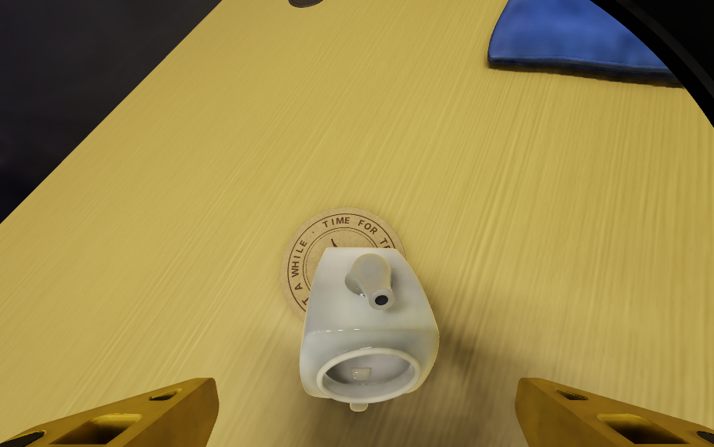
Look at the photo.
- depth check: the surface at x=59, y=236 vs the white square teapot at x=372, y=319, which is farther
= surface at x=59, y=236
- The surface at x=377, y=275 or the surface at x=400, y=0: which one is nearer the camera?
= surface at x=377, y=275
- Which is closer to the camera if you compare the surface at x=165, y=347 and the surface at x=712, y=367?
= surface at x=712, y=367
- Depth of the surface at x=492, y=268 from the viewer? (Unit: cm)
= 19.7
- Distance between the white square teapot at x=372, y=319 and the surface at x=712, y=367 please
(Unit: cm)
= 19.9
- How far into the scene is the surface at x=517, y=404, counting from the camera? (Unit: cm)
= 8.8
